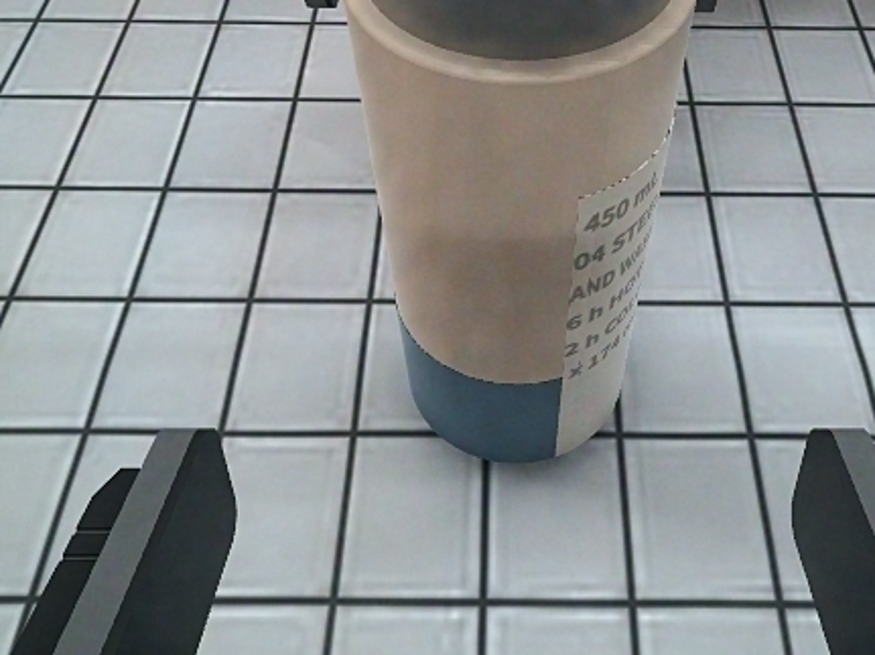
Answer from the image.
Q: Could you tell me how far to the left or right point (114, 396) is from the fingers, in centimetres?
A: 11.9 centimetres to the left
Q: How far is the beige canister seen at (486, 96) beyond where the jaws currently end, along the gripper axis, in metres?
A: around 0.036 metres
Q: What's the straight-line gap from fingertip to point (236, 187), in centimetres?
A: around 21.2 centimetres
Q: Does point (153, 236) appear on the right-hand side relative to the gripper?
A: no
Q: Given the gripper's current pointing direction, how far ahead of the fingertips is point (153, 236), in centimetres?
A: around 15.8 centimetres
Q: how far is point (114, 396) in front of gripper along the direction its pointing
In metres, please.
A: around 0.099 metres
